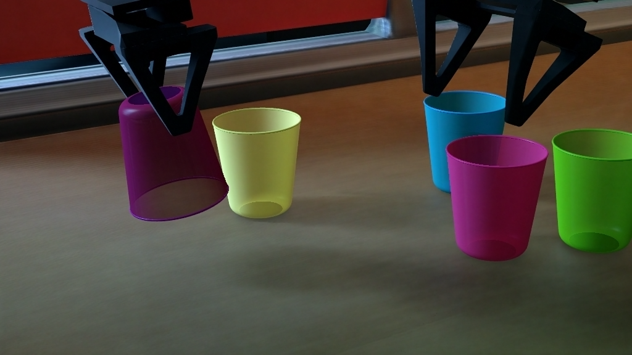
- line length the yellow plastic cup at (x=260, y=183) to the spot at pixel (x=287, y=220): 43 millimeters
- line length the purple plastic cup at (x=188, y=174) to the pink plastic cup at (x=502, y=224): 236 millimeters
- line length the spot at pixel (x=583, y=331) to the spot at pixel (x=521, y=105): 156 millimeters
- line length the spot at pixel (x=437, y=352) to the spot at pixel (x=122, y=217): 342 millimeters
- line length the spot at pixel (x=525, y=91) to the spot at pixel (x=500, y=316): 613 millimeters
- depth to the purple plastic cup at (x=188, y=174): 639 millimeters
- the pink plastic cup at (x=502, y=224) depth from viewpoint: 664 millimeters
